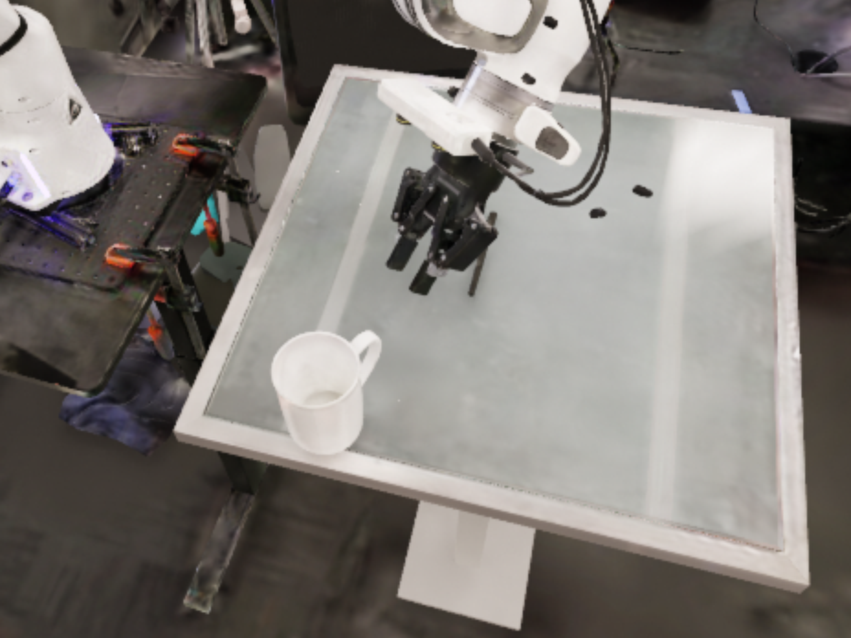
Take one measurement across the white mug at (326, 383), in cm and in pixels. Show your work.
Actual span ≈ 13.5 cm
Edges: (326, 331), (326, 454)
Apparent span = 454 - 331 = 123 px
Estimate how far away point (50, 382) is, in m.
1.025
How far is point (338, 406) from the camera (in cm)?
82.2
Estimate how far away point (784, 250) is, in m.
1.027
